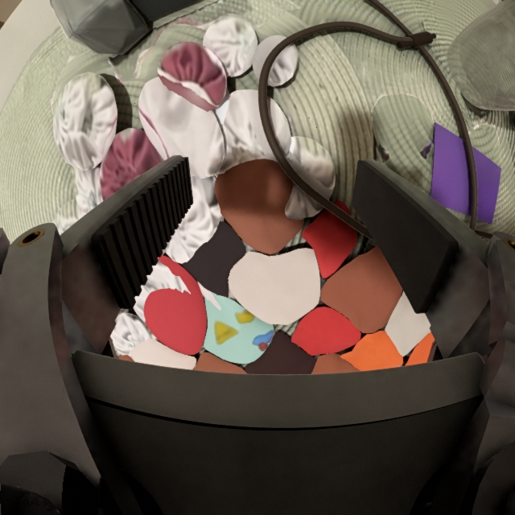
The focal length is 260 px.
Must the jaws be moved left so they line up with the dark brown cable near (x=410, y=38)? no
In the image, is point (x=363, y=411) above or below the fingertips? below
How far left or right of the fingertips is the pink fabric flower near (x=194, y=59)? left 49 mm
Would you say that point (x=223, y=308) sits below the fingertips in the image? yes
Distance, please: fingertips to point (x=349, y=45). about 139 mm
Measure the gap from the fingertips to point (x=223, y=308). about 109 mm
